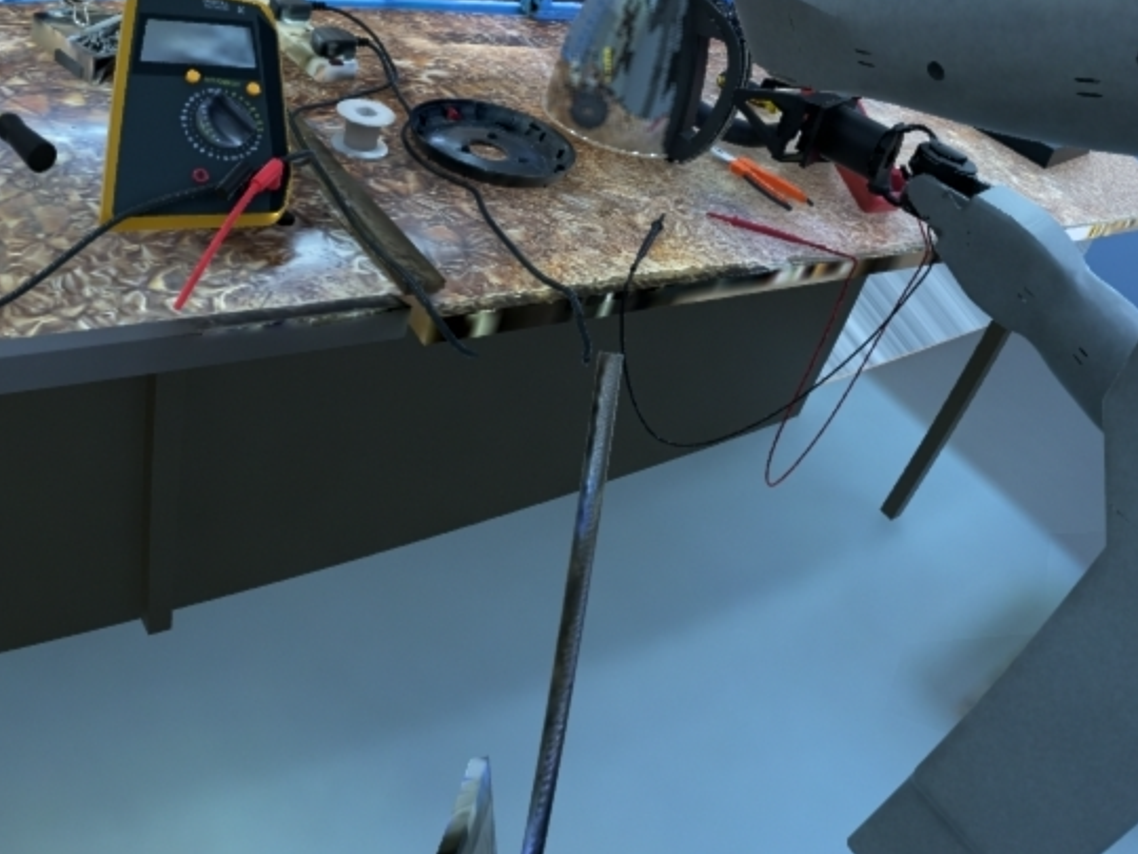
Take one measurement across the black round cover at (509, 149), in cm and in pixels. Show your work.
Real size ≈ 16.5 cm
Endpoints: (409, 116), (568, 169)
Size in the image = √((568 − 409)² + (169 − 116)²) = 168 px
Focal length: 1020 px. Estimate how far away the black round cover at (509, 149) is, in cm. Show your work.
Distance from the camera = focal length × real size ÷ size in the image = 1020 × 16.5 ÷ 168 = 100.2 cm
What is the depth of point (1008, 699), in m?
0.616
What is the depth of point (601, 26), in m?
1.012
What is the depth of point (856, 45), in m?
0.499
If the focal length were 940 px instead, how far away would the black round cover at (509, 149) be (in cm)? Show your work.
Distance from the camera = focal length × real size ÷ size in the image = 940 × 16.5 ÷ 168 = 92.3 cm
